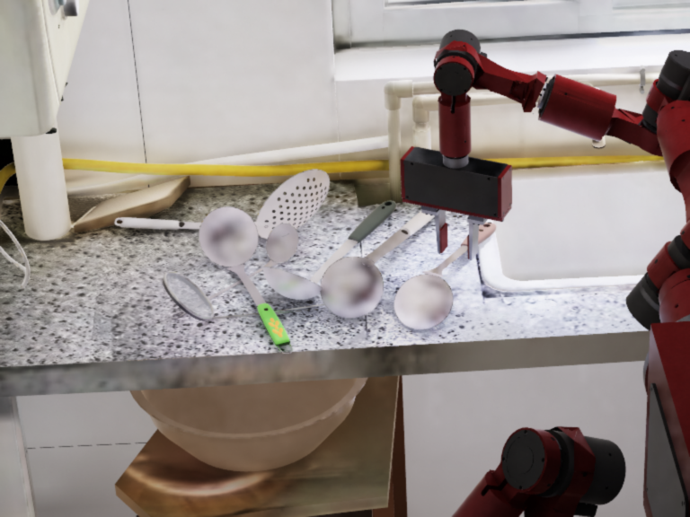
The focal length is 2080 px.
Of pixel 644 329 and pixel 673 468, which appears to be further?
pixel 644 329

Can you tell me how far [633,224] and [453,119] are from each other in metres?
0.558

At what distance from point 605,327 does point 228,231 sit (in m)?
0.609

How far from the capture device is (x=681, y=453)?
226.1cm

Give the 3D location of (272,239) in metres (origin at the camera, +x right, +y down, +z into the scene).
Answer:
(-0.112, -0.030, 3.202)

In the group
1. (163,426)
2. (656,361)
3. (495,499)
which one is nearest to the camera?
(495,499)

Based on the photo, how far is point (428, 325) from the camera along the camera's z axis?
300.9 centimetres

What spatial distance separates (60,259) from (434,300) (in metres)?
0.612

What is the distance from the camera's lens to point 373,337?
9.852ft

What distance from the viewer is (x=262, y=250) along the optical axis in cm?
321.6

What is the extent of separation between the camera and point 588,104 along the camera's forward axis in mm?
2969

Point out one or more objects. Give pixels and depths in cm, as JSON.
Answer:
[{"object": "brown handled steel ladle", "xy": [424, 292], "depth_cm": 301.3}, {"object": "small steel ladle", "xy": [278, 249], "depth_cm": 320.0}, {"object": "dark handled steel ladle", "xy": [289, 285], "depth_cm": 303.5}, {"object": "mesh strainer", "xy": [189, 291], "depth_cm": 309.0}, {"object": "white pipe", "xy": [44, 153], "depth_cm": 319.0}, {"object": "green handled steel ladle", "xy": [219, 242], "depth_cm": 319.7}]

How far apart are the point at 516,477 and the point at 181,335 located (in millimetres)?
1268

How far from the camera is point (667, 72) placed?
9.650ft

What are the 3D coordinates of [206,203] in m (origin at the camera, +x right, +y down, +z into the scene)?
(-0.224, -0.089, 3.344)

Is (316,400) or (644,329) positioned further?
(316,400)

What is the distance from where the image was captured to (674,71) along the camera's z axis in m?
2.930

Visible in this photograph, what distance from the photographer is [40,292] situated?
3.146 m
